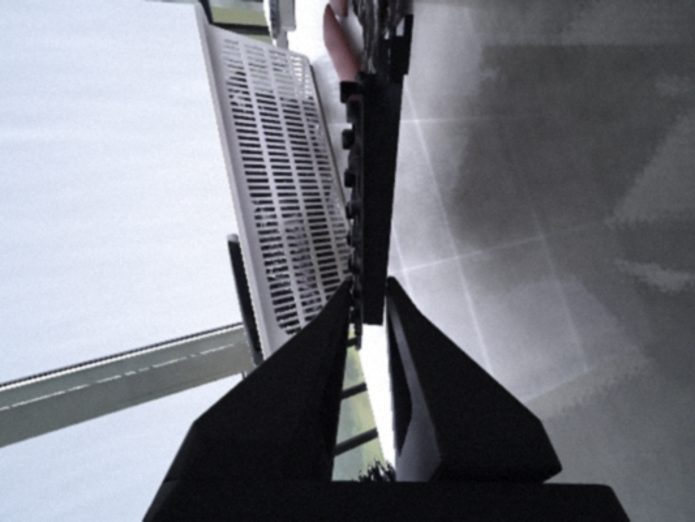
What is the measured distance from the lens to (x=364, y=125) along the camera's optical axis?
7.4 centimetres

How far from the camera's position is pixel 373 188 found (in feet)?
0.279

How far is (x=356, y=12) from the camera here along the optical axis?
18.6 cm

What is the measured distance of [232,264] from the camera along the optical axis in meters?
0.389

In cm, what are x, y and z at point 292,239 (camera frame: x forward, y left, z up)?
(31.5, 6.4, 2.6)

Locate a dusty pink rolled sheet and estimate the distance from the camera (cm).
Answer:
[334,42], 24.2 cm

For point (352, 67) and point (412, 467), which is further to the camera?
point (352, 67)

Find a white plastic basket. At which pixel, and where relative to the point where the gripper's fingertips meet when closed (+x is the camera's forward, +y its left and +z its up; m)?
(252, 253), offset (0.177, 0.113, 0.020)

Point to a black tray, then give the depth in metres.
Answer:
(368,197), 0.087 metres

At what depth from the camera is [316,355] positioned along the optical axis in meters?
0.063

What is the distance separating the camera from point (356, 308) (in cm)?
10.6

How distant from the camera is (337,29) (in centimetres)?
23.4

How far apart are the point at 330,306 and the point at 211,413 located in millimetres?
46

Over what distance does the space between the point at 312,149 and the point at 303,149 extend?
33mm

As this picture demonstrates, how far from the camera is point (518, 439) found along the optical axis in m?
0.037

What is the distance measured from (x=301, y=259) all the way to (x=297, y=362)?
0.266 m

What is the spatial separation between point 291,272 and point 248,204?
0.297ft

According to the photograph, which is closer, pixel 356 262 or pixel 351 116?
pixel 351 116

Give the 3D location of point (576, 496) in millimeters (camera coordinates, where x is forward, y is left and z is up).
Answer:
(34, -34, -35)
